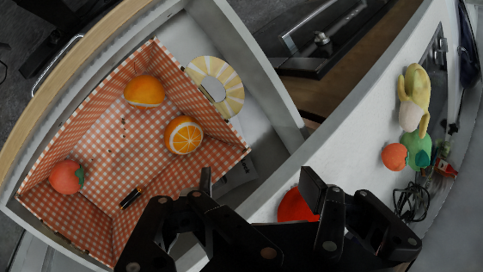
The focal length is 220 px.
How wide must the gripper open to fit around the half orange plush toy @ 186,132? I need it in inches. 2.2 inches.
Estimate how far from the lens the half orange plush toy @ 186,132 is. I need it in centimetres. 29.0 centimetres.
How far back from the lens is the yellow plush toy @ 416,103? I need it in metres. 0.238 metres.
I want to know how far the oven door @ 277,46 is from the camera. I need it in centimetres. 56.0 centimetres.
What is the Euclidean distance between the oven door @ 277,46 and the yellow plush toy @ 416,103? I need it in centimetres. 43.1 centimetres.
